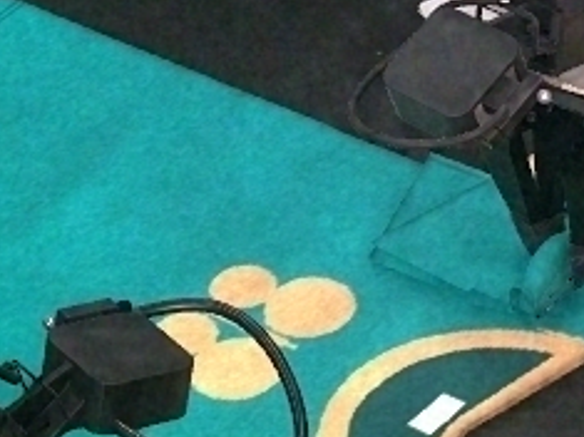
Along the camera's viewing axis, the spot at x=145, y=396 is 5.7 ft out.
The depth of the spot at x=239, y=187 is 6.8 ft.
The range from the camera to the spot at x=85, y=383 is 5.6 ft.
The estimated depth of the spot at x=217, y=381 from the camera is 6.4 ft.
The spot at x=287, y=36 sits 7.1 ft from the camera.
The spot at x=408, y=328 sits 6.5 ft from the camera.
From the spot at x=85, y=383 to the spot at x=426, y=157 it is 1.3 ft.
